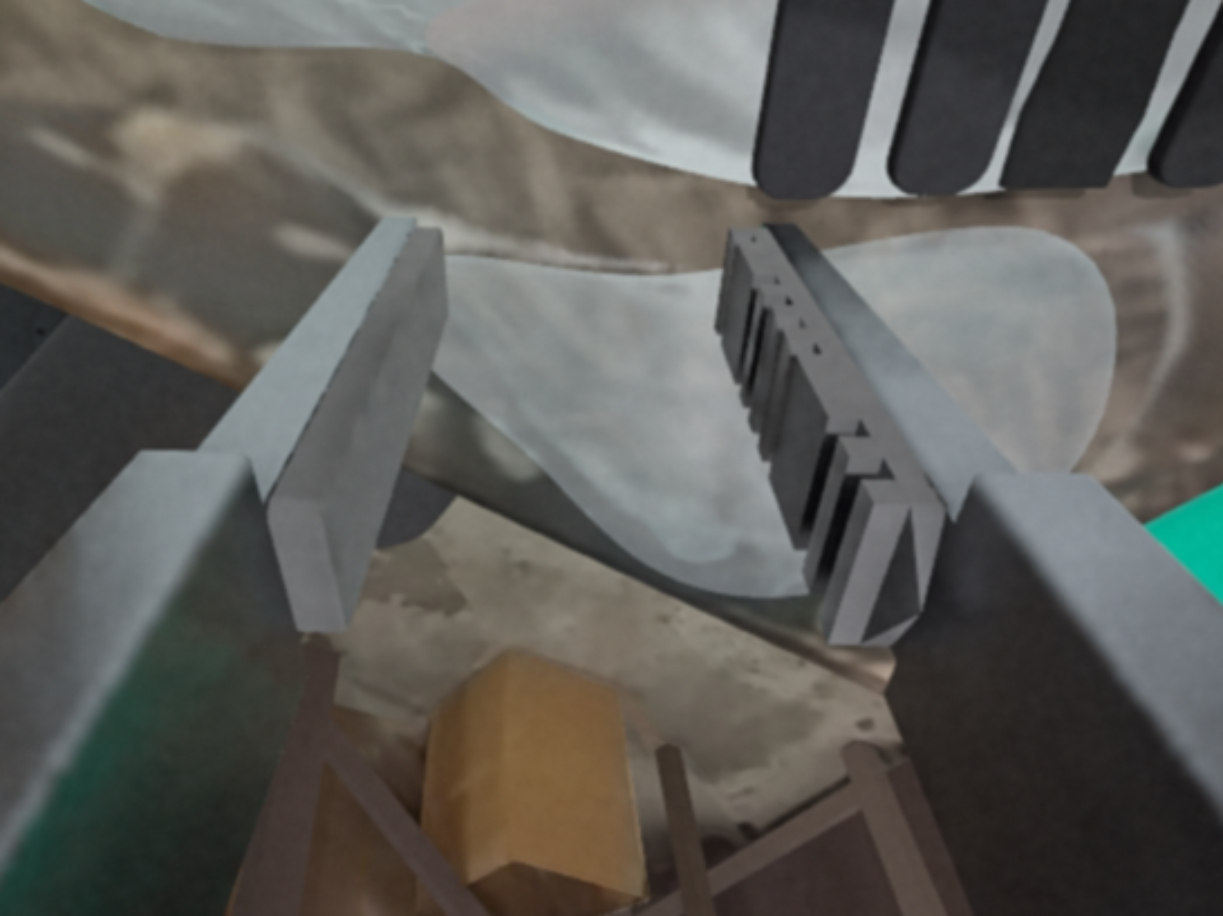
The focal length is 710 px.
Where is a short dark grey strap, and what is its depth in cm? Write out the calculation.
Position in the image: (814, 108)
Edges: (768, 59), (875, 77)
Apparent span = √((875 − 768)² + (77 − 59)²) = 109 px
True span ≈ 1.8 cm
Distance = focal length × true span / apparent span = 710 × 1.8 / 109 = 11.7 cm
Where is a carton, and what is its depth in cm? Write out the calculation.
Position in the image: (565, 800)
Edges: (423, 809), (631, 777)
Apparent span = √((631 − 423)² + (809 − 777)²) = 210 px
True span ≈ 45.4 cm
Distance = focal length × true span / apparent span = 710 × 45.4 / 210 = 153.5 cm
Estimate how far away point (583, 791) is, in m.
1.45
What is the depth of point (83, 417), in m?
0.46
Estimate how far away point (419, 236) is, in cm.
7.3
